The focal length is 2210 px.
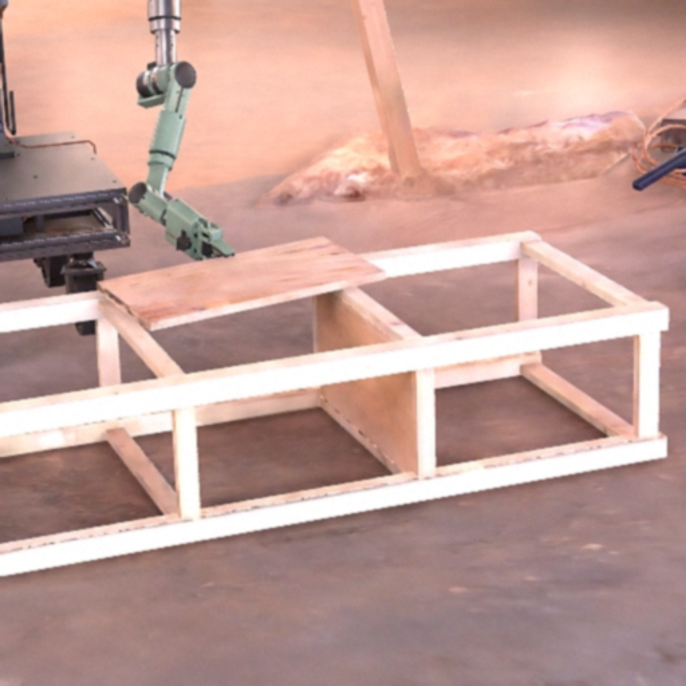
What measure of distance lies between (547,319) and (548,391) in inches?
20.00

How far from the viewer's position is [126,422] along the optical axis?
4451mm

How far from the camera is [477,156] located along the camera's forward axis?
6343mm

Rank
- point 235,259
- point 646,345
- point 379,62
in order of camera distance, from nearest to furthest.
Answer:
point 646,345 < point 235,259 < point 379,62

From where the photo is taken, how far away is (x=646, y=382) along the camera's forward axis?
4.226 meters

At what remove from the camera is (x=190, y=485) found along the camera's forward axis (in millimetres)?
3951

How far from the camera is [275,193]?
20.090ft

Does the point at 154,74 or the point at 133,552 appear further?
the point at 154,74

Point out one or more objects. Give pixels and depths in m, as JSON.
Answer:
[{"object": "light brown wooden board", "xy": [137, 299], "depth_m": 4.286}]

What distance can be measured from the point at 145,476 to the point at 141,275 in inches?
17.31

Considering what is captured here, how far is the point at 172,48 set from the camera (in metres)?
4.891

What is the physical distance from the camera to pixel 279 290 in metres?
4.323

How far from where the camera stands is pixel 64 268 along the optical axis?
497.9cm

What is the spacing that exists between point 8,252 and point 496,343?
128.2 centimetres

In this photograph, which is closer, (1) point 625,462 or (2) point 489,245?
(1) point 625,462

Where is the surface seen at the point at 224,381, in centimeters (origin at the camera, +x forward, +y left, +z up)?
(389.5, 20.9, -6.7)

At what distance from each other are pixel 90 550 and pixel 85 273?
3.897ft

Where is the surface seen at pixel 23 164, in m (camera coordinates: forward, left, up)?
(5.092, 0.736, 0.412)
